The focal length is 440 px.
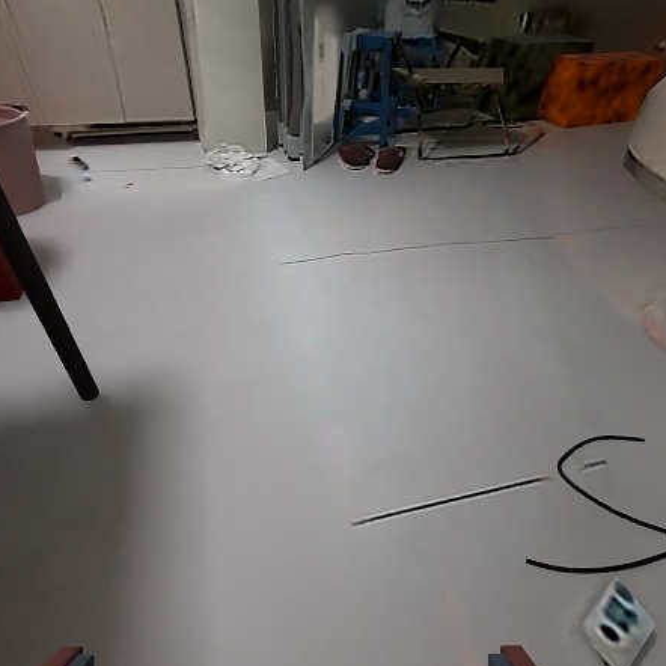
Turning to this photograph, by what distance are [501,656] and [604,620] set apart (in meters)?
0.784

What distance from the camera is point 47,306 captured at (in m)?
0.800

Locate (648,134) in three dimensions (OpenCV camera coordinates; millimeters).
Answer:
(676, -424, 947)

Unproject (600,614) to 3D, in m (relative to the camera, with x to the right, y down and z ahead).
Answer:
(0.409, 0.432, 0.667)

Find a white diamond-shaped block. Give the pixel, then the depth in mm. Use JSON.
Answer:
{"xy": [623, 626], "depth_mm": 656}

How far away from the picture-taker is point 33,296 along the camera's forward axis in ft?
2.552

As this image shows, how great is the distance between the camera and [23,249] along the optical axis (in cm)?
72.7

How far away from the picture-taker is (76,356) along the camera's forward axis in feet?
2.924

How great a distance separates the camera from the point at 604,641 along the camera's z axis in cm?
64.0

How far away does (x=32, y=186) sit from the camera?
157.5 centimetres

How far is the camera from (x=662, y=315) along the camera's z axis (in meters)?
1.243

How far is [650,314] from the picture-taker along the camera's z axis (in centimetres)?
125.5
